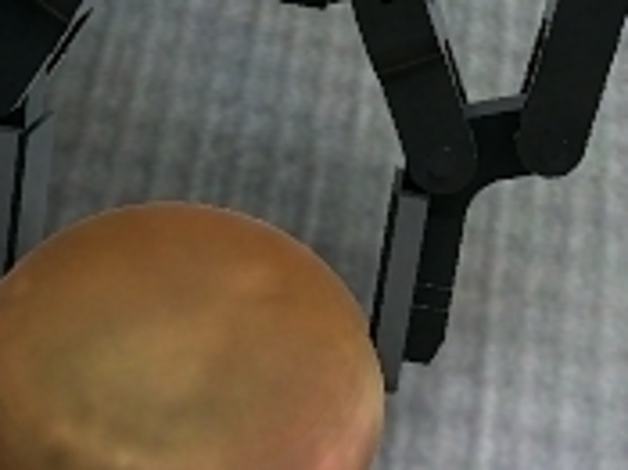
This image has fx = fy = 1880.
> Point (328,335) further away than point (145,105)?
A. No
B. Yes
A.
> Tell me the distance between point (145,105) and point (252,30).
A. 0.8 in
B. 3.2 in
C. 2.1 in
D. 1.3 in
D.
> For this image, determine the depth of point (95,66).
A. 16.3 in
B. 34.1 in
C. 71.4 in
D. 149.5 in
A.
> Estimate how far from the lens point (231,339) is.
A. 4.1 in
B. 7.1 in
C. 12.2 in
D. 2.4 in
C.
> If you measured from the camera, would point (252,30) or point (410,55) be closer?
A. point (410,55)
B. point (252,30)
A.
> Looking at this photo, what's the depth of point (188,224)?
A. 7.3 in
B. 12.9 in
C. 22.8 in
B.
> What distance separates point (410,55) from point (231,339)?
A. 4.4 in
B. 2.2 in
B.
